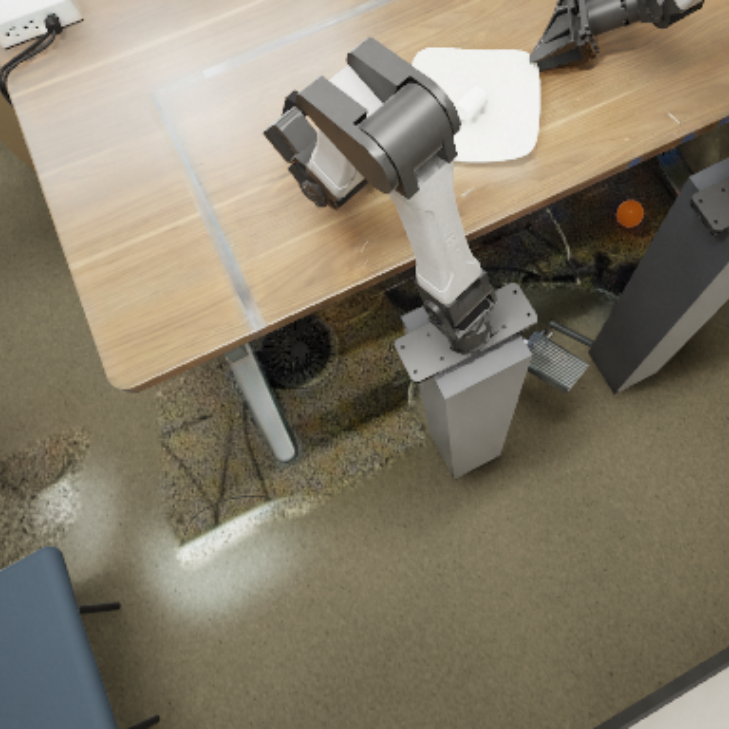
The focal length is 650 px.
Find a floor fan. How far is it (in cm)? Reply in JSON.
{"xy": [314, 346], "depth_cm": 183.3}
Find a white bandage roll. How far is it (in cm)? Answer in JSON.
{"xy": [471, 101], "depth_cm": 100.9}
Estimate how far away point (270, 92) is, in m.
1.064
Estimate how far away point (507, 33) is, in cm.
109.7
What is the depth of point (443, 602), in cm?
164.6
